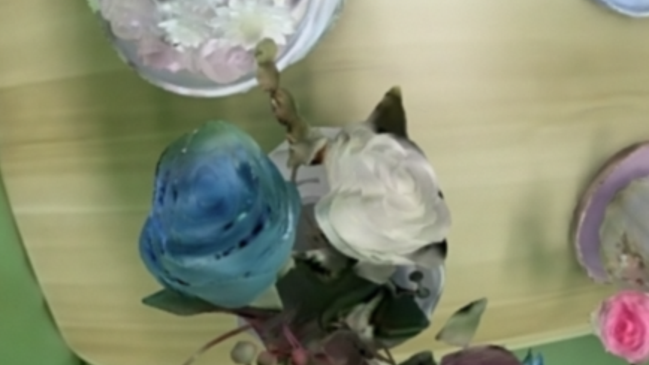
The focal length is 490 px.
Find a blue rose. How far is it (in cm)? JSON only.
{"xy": [240, 240], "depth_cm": 10.1}
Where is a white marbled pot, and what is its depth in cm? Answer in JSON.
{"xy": [362, 252], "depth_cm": 12.8}
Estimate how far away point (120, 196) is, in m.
0.304
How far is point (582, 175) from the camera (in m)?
0.302
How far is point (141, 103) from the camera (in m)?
0.282
